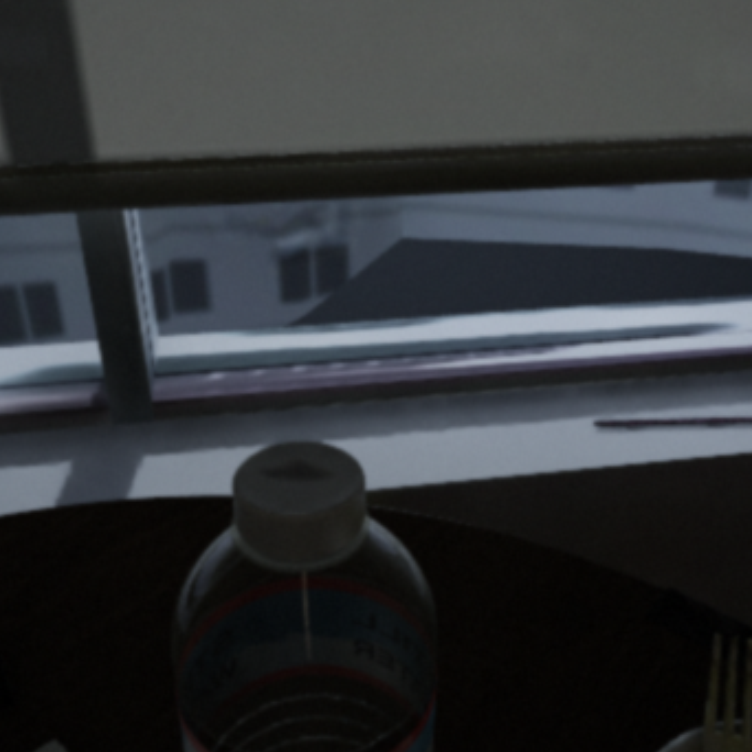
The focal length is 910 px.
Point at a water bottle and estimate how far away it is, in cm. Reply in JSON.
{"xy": [258, 634], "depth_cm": 19.2}
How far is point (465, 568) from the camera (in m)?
0.462
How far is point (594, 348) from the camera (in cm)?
102.0
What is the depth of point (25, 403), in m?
0.909
